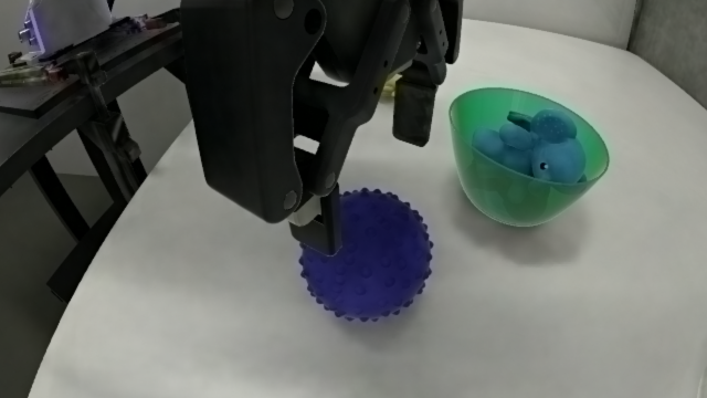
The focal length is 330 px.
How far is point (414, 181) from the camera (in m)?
0.328
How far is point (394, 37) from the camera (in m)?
0.095
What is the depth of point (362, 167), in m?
0.345
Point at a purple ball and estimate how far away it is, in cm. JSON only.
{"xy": [402, 250], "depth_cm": 17.3}
